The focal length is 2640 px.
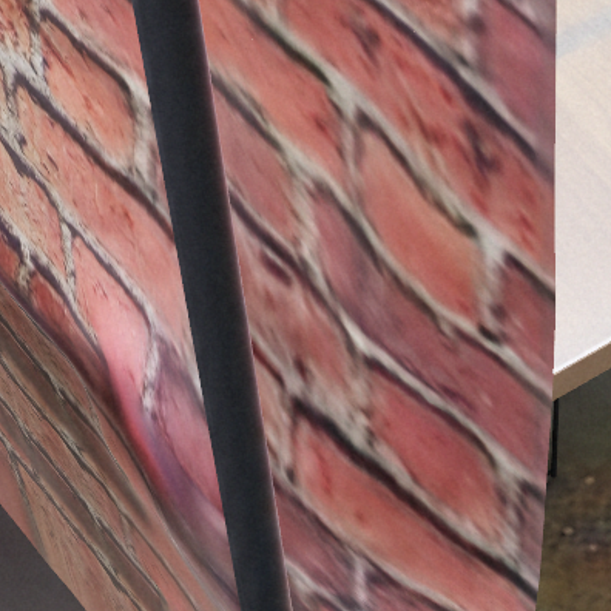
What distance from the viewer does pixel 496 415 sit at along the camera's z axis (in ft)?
3.836

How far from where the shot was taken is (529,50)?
98.6 centimetres

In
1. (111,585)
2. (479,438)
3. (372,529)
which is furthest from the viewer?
(111,585)

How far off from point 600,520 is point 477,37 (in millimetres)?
1546

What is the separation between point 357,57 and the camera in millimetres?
1124

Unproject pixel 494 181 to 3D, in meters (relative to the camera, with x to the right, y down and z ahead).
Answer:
(0.076, -0.050, 1.060)

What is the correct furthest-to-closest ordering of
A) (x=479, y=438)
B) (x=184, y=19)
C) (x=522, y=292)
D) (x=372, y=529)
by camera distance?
(x=372, y=529) > (x=479, y=438) > (x=522, y=292) > (x=184, y=19)

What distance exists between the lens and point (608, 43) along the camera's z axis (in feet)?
5.575

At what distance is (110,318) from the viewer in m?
1.493

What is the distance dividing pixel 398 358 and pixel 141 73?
22.9 centimetres

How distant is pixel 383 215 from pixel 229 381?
144mm

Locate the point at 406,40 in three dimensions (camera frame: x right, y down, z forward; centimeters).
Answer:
(4.1, -10.8, 107.9)

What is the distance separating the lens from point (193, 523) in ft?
4.825

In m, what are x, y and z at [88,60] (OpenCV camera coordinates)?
(-0.114, -0.128, 1.388)

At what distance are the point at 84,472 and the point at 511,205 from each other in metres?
0.744

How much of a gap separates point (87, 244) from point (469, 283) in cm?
41.6

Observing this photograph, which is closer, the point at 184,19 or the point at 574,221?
the point at 184,19

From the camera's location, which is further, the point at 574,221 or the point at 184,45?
the point at 574,221

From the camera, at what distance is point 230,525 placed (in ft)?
3.704

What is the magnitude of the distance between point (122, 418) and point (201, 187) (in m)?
0.582

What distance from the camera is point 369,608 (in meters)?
1.366

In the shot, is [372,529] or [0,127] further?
[0,127]

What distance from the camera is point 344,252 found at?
1217mm
